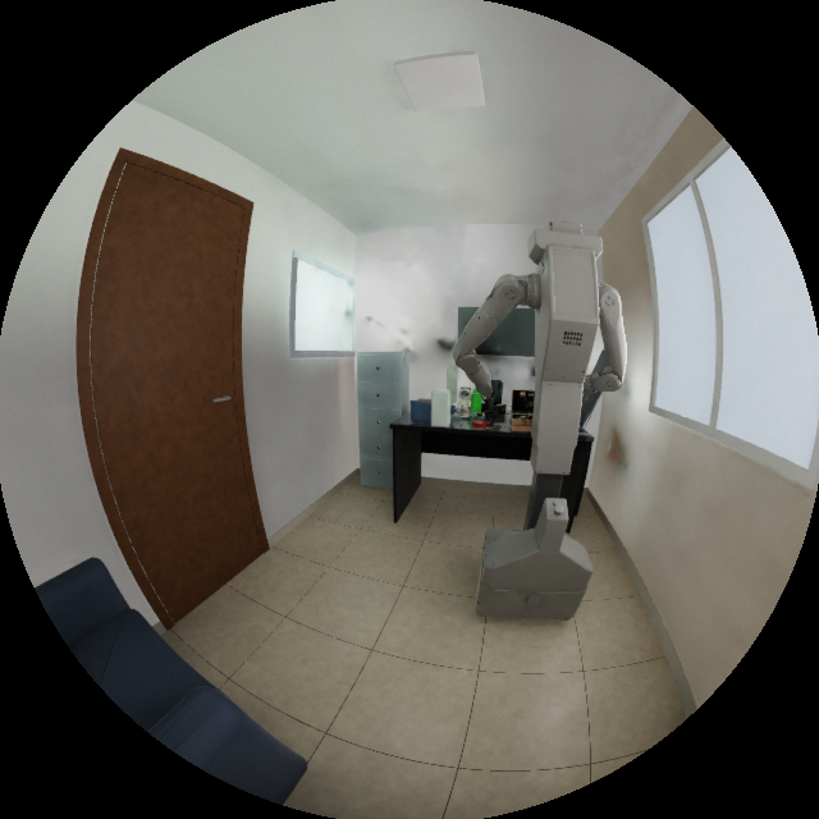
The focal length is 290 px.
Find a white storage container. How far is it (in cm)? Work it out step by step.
Pixel: (437, 394)
Opposite edges: (441, 389), (441, 427)
Span in pixels = 427 - 389 = 38 px
True span ≈ 23.0 cm
Distance = focal length × true span / span in pixels = 290 × 23.0 / 38 = 175.5 cm
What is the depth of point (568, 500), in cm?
172.4
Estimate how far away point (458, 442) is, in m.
2.44
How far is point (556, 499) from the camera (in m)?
0.96
